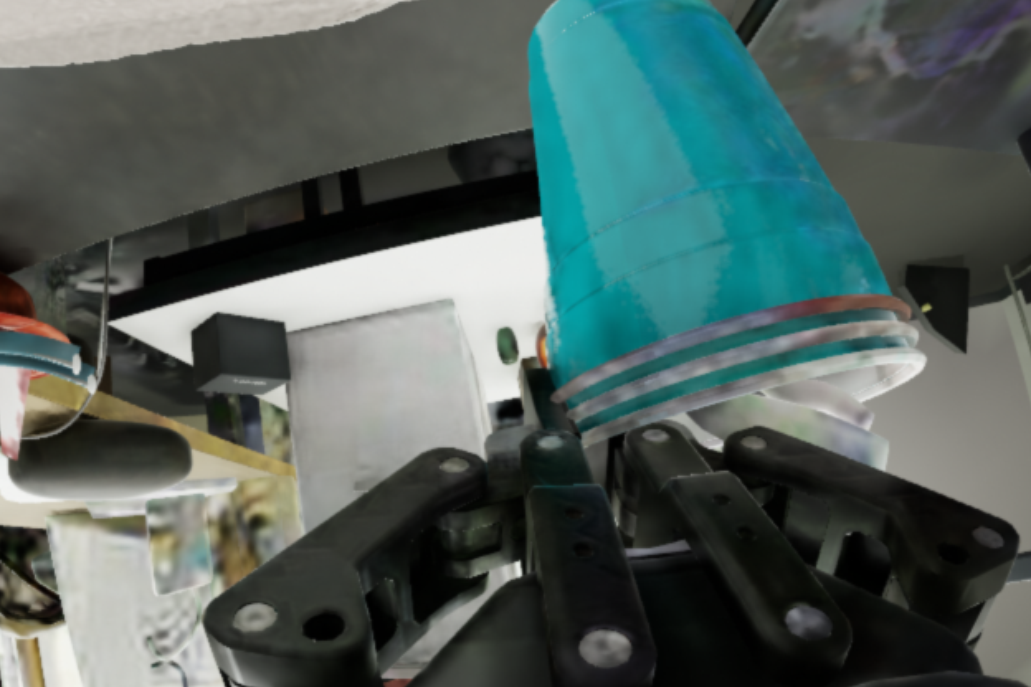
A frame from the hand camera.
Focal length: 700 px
What's the small black box at pixel [243, 349]'s width? -> 0.113 m
How distant is the blue cups at pixel [749, 326] from the small black box at pixel [243, 349]? -> 0.687 m
Depth of the small black box at pixel [243, 349] from the viewer? -> 0.744 m
Who is nearer to the camera, the dark case at pixel [73, 454] or the blue cups at pixel [749, 326]? -> the blue cups
